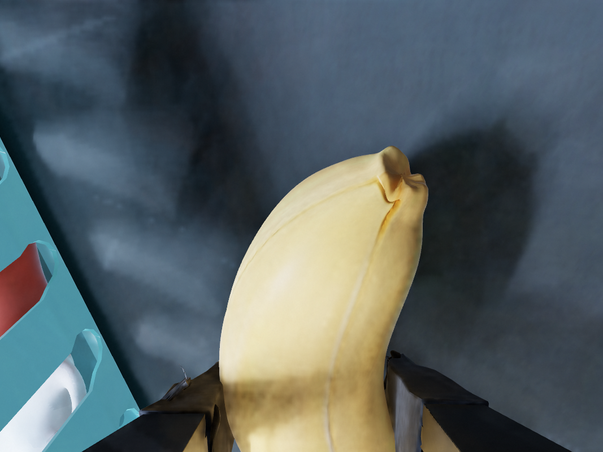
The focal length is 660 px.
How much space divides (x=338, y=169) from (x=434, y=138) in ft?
0.135

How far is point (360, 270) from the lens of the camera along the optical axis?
110mm

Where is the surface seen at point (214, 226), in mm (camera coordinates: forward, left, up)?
(183, 24, 0)

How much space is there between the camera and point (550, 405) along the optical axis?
0.169 meters

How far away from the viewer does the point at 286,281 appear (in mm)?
112

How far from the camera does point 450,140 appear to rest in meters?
0.147

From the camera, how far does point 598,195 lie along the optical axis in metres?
0.140

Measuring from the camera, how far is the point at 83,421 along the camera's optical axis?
0.188 metres

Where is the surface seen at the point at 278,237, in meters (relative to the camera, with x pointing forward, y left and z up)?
(0.114, 0.004, -0.002)

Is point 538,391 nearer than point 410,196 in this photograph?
No

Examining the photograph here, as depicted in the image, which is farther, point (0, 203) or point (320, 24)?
point (0, 203)

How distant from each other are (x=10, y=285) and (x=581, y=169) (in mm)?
151

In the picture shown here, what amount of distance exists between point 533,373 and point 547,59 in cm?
7.9

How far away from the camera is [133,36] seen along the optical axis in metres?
0.165

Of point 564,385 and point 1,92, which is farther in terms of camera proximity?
point 1,92

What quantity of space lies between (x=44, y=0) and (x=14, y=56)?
21mm

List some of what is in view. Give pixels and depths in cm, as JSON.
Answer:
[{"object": "yellow banana", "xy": [272, 370], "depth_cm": 11.9}]

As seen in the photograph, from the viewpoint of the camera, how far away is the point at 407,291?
120 mm
